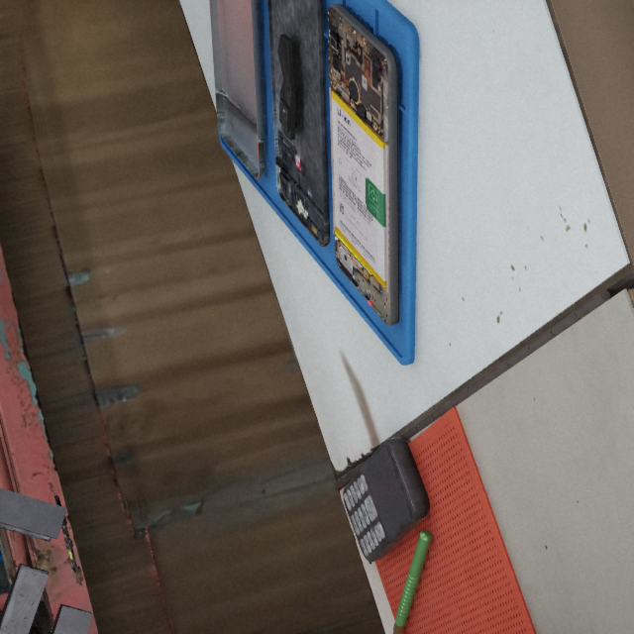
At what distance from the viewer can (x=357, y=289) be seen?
1034mm

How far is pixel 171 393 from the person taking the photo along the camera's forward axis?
83.20 inches

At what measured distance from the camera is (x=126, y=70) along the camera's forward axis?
2.216 m

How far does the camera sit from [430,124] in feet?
2.987

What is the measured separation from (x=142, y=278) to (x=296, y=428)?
0.247 metres

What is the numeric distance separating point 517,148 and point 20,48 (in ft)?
4.756

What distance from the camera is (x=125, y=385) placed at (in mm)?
2102

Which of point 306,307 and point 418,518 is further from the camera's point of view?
point 306,307

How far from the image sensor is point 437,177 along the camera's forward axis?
3.012 feet

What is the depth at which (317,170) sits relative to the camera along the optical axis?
1.056 metres

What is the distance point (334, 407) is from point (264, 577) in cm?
96.4

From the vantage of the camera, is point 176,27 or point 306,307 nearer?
point 306,307

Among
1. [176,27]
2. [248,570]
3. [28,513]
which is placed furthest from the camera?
[176,27]

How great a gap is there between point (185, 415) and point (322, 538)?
8.16 inches

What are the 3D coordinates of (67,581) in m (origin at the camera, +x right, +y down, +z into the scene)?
(-0.245, 0.261, 1.841)

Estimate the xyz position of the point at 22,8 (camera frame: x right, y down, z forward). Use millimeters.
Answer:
(-348, -364, 2205)

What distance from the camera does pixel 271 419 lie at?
2134 millimetres
